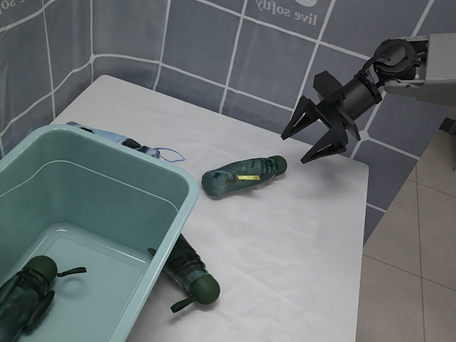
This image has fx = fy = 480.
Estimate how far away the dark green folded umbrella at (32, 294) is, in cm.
59.0
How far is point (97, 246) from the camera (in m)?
0.699
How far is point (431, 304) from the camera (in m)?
1.764
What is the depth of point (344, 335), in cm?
69.3
